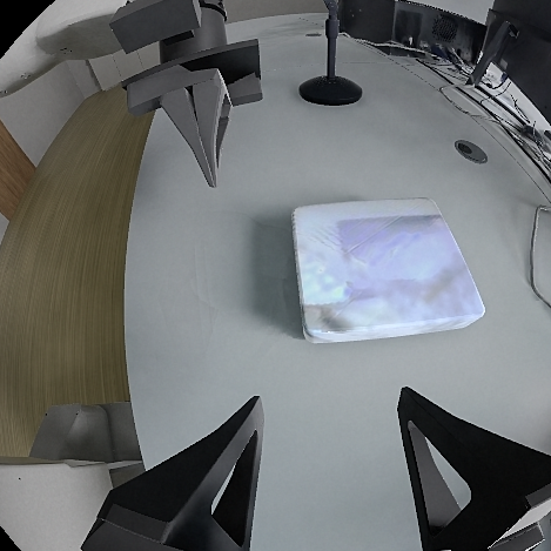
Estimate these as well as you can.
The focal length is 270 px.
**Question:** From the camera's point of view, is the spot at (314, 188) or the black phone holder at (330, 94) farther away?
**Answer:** The black phone holder at (330, 94)

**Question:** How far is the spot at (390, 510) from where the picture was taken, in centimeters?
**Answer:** Approx. 13.3 centimeters

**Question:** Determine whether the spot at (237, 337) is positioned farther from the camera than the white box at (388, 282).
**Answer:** Yes

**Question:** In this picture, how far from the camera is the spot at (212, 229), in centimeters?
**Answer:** Approx. 27.6 centimeters

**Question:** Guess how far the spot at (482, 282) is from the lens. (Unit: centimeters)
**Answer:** Approx. 20.7 centimeters

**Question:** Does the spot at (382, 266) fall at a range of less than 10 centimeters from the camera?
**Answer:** No

